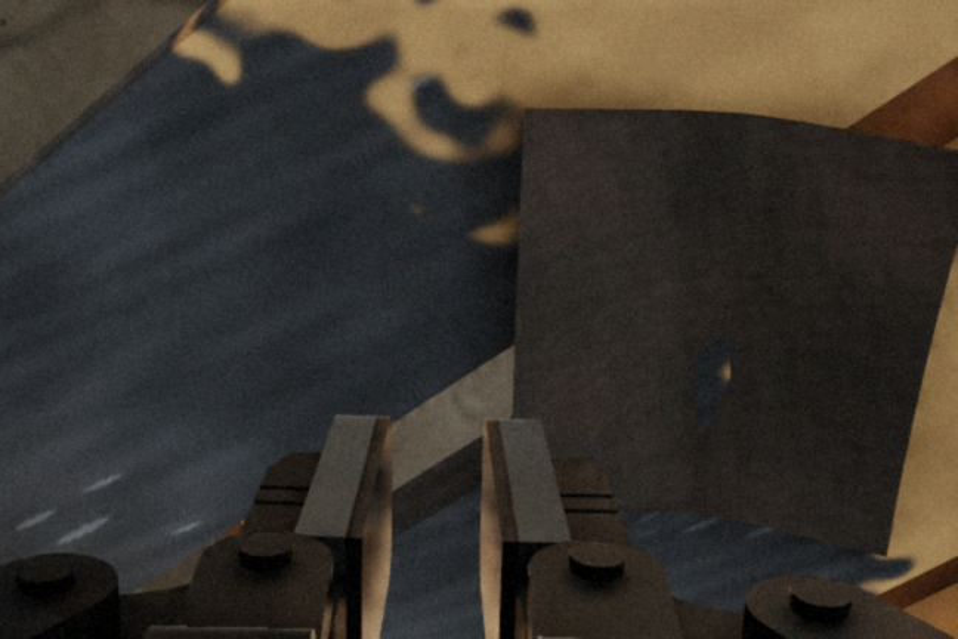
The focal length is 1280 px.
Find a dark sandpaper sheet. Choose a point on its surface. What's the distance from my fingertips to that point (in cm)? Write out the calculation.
Where the fingertips would meet: pixel (435, 514), depth ≈ 15.4 cm
Dark sandpaper sheet: pixel (838, 265), depth ≈ 23.9 cm
Forward = object depth - fingertip depth = 23.9 - 15.4 = 8.5 cm
Right of the fingertips ≈ 7.8 cm
Down from the fingertips ≈ -3.3 cm
Distance = √(forward² + right² + down²) = √(8.5² + 7.8² + (-3.3)²) = 12.0 cm
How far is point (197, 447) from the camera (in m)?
0.274
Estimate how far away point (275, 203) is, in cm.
24.3
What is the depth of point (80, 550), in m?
0.292
